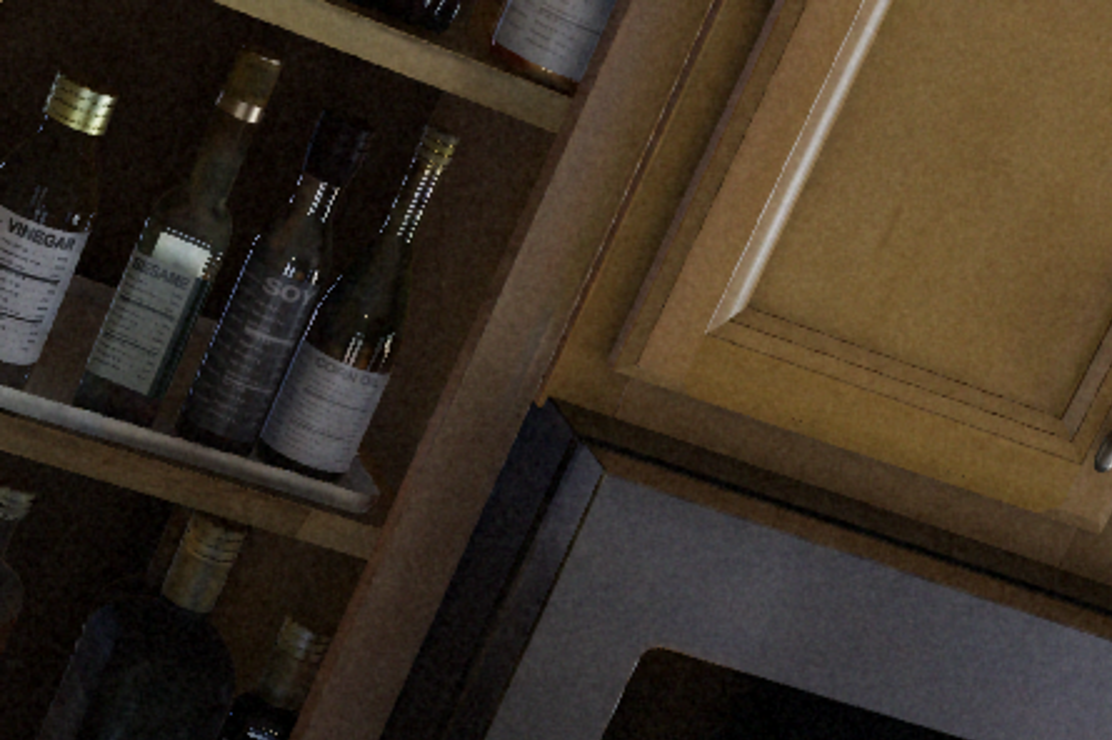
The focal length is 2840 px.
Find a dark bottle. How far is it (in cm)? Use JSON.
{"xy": [263, 346], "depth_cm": 149.7}
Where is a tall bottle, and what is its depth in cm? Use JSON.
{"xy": [138, 328], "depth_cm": 147.4}
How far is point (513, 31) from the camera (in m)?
1.478
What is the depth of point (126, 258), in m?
1.715
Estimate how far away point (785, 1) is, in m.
1.445
